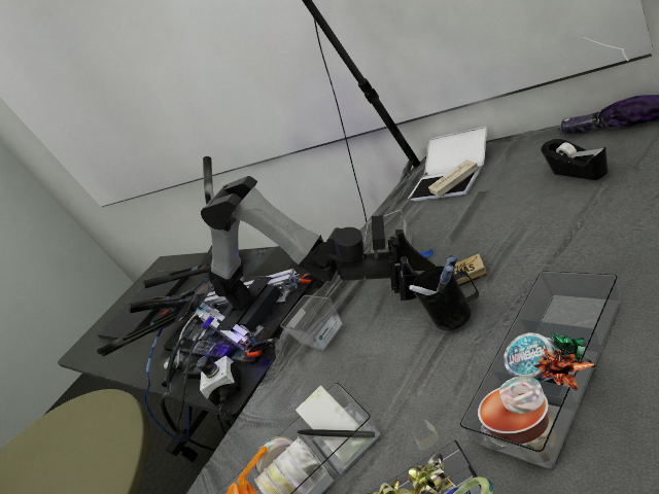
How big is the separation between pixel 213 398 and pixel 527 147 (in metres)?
1.028

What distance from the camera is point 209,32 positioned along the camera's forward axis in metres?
1.798

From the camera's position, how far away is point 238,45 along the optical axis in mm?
1775

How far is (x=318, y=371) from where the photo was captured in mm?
1149

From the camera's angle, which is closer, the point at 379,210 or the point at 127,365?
the point at 379,210

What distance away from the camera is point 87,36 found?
2.152m

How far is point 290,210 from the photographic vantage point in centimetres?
229.6

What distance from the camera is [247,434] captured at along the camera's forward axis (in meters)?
1.113

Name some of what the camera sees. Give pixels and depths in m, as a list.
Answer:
- white rectangular block (319, 400): 0.979 m
- wooden block (455, 177): 1.412 m
- clear plastic holder (311, 313): 1.268 m
- white ribbon spool (284, 459): 0.884 m

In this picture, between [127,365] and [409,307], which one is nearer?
[409,307]

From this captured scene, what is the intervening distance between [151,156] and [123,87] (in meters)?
0.377

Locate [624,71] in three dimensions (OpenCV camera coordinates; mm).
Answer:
(692, -412, 1234)

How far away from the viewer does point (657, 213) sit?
98.1 centimetres

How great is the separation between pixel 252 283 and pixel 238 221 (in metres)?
0.327

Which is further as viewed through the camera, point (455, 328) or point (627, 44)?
point (627, 44)

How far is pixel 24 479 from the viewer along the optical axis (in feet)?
4.848

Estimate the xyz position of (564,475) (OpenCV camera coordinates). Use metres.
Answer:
(0.317, 0.309, 0.709)

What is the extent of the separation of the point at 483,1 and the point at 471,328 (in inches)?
31.81
